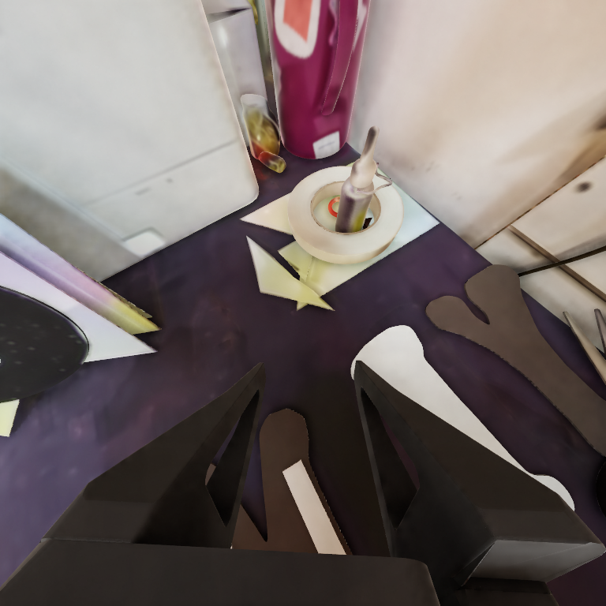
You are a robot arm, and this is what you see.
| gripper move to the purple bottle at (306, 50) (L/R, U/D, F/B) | Left: 7 millimetres / up: 238 millimetres / forward: 187 millimetres |
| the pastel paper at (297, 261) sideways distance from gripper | Left: 15 millimetres |
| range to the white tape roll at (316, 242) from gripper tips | 144 millimetres |
